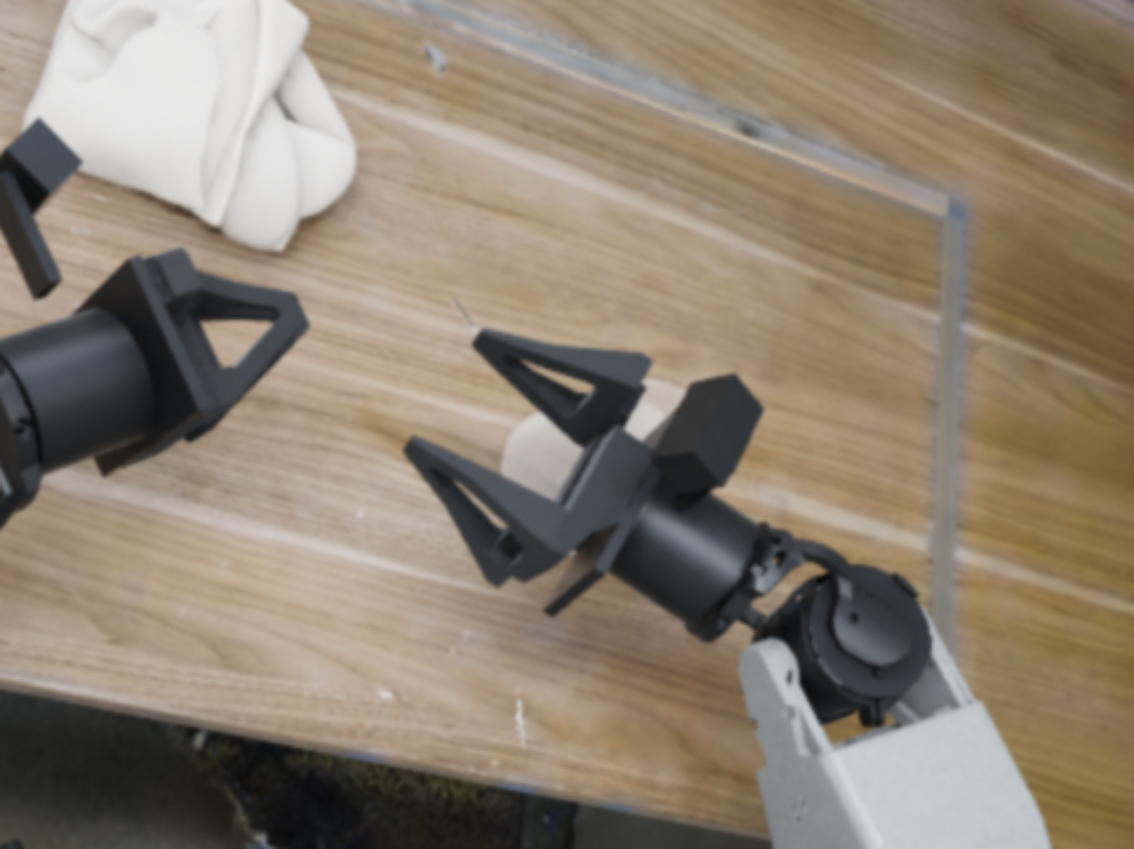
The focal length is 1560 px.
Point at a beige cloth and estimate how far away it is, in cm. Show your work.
Pixel: (196, 104)
Endpoints: (68, 4), (338, 109)
Size in pixels = √((338 − 68)² + (109 − 4)²) = 290 px
Physical size ≈ 15.6 cm
Depth = focal length × physical size ÷ size in pixels = 1560 × 15.6 ÷ 290 = 83.9 cm
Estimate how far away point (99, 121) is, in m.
0.827
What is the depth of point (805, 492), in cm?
103.8
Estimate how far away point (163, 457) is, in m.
0.852
